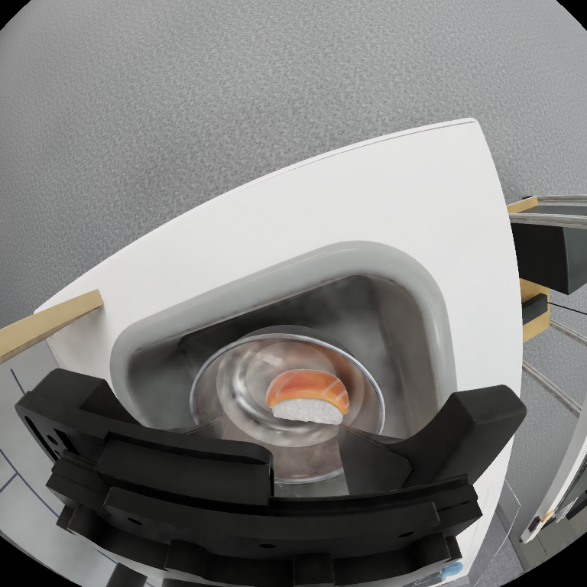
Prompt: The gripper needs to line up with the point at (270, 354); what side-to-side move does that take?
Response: 0.8 centimeters to the left

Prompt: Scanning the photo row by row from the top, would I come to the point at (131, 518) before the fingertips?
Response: no

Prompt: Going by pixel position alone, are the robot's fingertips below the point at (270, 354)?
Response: yes

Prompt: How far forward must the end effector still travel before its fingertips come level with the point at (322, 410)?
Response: about 1.7 centimeters

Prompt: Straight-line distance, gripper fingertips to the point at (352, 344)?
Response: about 7.6 centimeters

